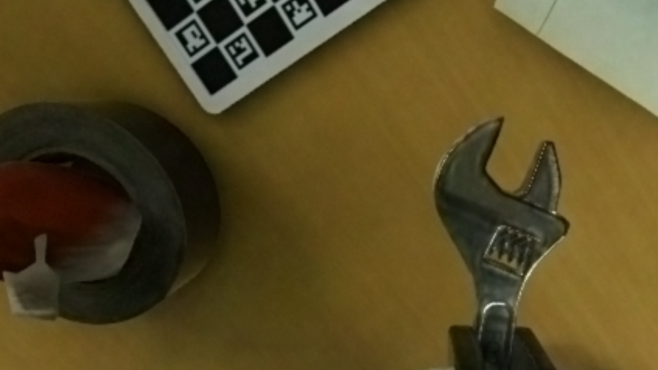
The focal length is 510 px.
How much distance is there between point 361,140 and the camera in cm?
31.2

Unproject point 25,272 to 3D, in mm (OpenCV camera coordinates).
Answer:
(-130, 42, 249)

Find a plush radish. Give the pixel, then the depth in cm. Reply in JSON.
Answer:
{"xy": [30, 238], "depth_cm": 25.9}

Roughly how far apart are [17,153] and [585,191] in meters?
0.318

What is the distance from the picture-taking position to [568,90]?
0.280 metres

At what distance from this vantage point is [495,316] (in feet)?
0.490

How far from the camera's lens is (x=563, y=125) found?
28.4cm

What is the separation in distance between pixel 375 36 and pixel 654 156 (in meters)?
0.176

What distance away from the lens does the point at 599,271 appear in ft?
0.963

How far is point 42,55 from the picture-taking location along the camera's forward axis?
345 mm

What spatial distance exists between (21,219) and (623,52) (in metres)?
0.282

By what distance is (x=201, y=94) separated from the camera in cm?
32.2

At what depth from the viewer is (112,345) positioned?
378 millimetres

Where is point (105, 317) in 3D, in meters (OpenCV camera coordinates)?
(-0.127, 0.082, 0.319)
